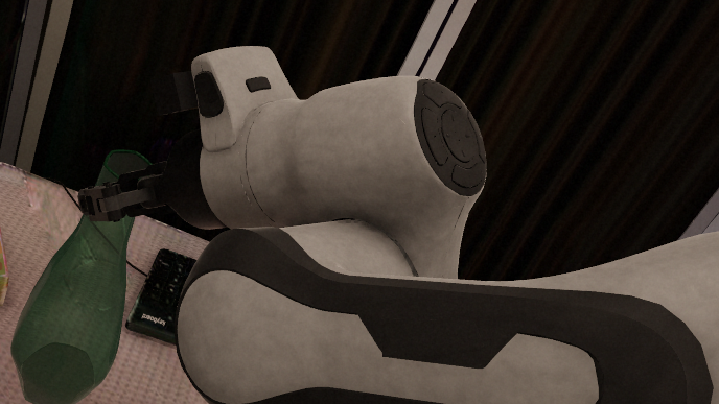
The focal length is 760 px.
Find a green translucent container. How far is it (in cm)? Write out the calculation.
Pixel: (55, 371)
Edge pixels: (29, 297), (122, 320)
Size in the image = √((122 - 29)² + (320 - 297)²) = 96 px
Physical size ≈ 8.4 cm
Distance from the camera = focal length × physical size / size in the image = 760 × 8.4 / 96 = 66.5 cm
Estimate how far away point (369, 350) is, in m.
0.329
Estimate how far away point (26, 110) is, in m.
1.314
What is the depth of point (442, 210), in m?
0.419
